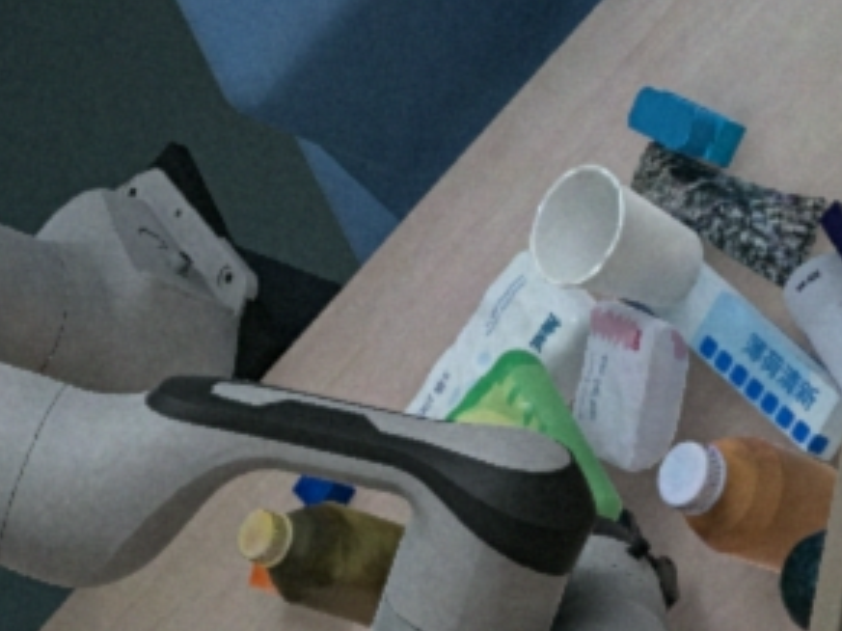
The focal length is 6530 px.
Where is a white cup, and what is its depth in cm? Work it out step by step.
Position in the image: (617, 247)
Edge pixels: (541, 200), (682, 300)
Span in pixels = sqrt((682 - 541)^2 + (300 - 200)^2) = 173 px
Real span ≈ 10.6 cm
Depth = focal length * real span / span in pixels = 6530 * 10.6 / 173 = 400.1 cm
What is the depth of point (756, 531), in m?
3.810
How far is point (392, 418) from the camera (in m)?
3.674
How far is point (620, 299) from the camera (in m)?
4.037
